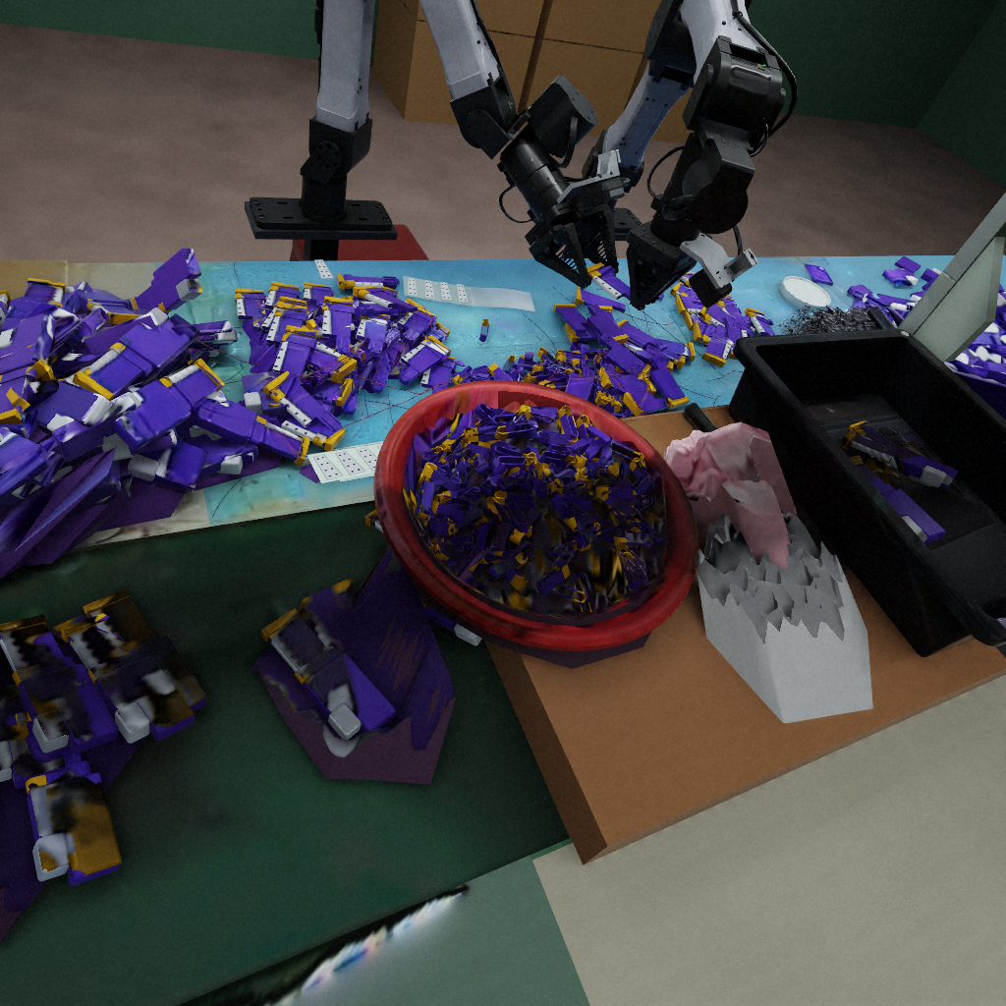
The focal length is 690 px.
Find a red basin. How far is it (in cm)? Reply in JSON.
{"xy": [460, 604], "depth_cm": 56.9}
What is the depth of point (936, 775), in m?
0.690
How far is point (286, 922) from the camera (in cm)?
48.7
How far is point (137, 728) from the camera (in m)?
0.514
